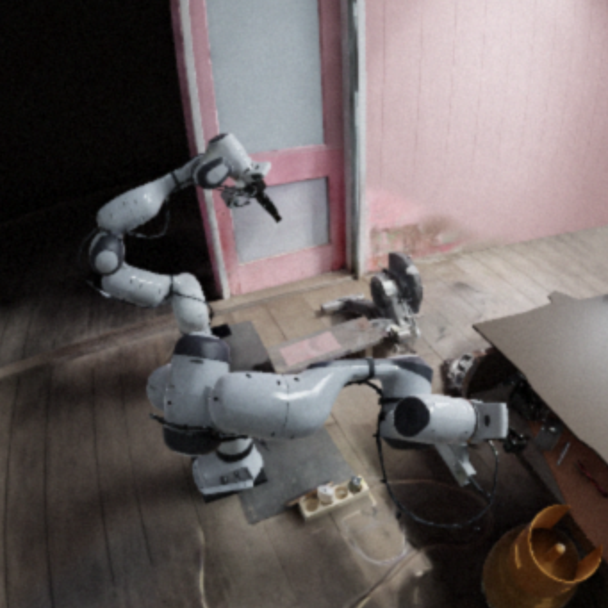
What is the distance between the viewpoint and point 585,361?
0.937m

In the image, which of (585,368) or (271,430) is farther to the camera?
(585,368)

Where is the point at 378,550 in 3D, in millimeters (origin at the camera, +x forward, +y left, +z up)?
(971, -199, -669)

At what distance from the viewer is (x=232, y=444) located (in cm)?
105.6

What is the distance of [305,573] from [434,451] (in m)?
0.570

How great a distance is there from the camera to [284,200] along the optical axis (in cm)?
179.8

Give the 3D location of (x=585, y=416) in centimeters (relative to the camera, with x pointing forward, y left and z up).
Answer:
(78.7, -66.3, -25.3)

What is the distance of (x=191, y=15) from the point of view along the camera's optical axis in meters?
1.233

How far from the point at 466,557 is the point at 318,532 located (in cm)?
42.8

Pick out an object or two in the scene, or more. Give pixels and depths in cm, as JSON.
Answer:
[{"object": "orange gas bottle", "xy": [523, 580], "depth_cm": 66.5}, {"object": "cream rectangular block", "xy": [314, 505], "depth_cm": 107.5}]

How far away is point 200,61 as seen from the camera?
52.94 inches

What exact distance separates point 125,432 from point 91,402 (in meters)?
0.245

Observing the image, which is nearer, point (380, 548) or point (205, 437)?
point (205, 437)

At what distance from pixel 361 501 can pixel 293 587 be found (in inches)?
12.90

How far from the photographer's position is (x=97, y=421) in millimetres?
1373

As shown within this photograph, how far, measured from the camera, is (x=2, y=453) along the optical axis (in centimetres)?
123.0

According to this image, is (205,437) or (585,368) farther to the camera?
(585,368)

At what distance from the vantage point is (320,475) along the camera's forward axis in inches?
46.43
